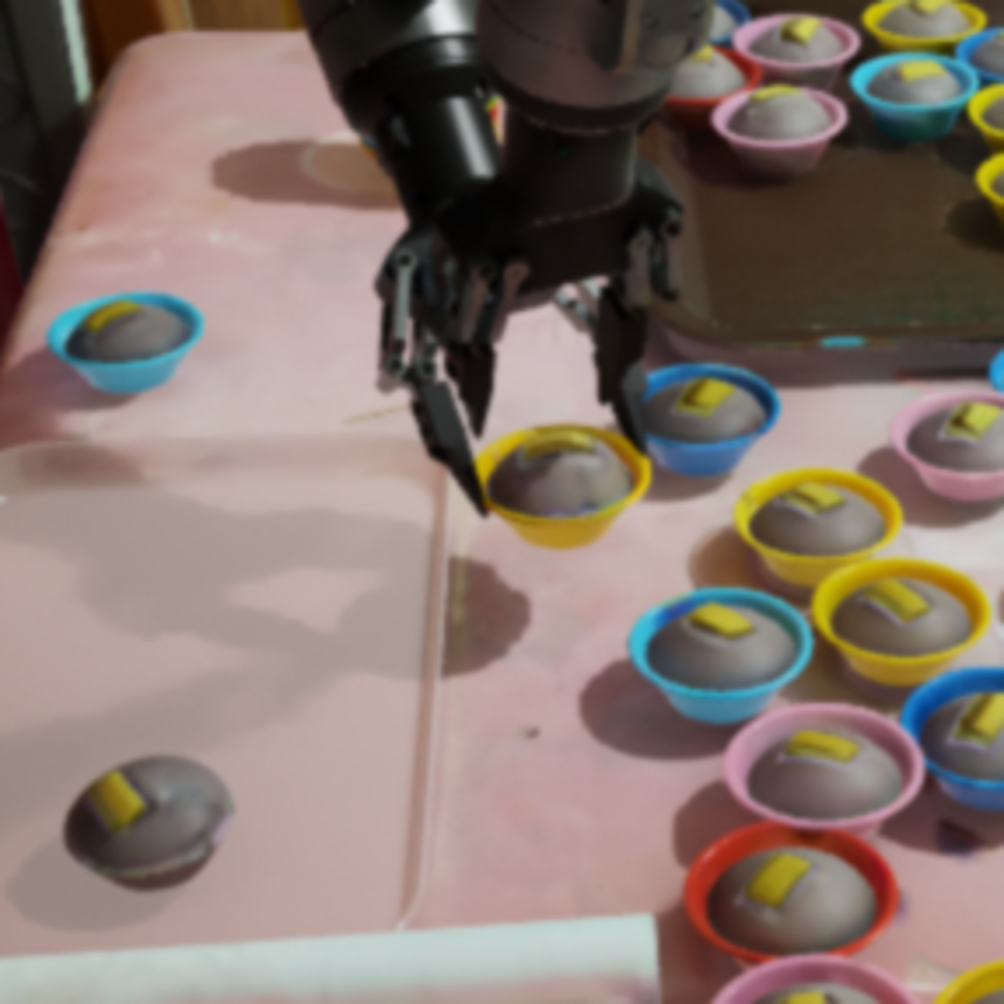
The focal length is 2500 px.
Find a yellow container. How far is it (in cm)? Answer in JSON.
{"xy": [848, 575], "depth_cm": 108.9}
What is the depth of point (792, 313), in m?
1.318
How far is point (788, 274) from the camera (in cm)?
135.2
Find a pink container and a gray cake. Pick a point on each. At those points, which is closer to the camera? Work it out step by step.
Pink container: at (984, 484), depth ≈ 116.4 cm
Gray cake: at (582, 477), depth ≈ 105.0 cm
Comparison: 105.0 < 116.4
Closer: gray cake
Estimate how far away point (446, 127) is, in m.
1.064
